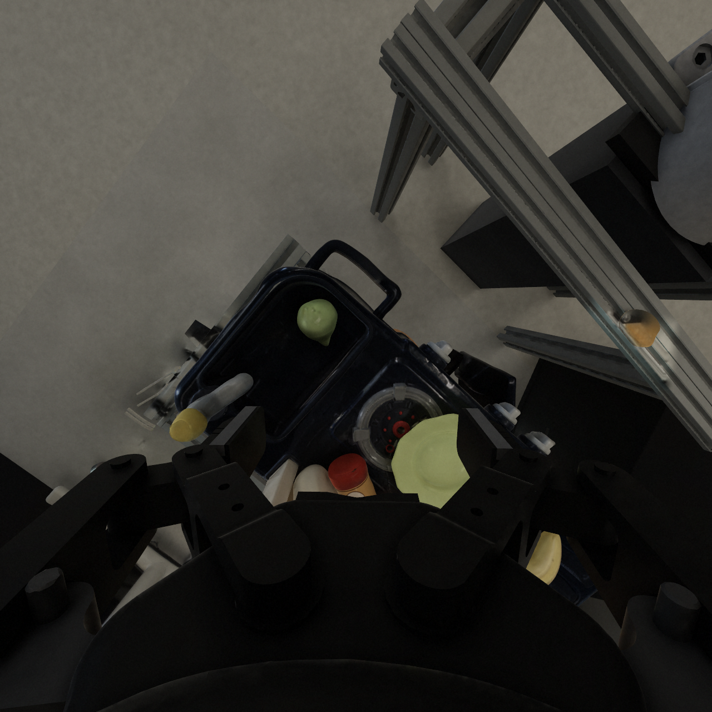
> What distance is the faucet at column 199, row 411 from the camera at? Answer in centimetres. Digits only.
25.3
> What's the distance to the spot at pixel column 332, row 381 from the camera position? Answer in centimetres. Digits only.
28.9
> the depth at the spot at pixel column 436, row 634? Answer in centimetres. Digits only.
4.9
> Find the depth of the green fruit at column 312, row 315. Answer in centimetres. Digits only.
26.9
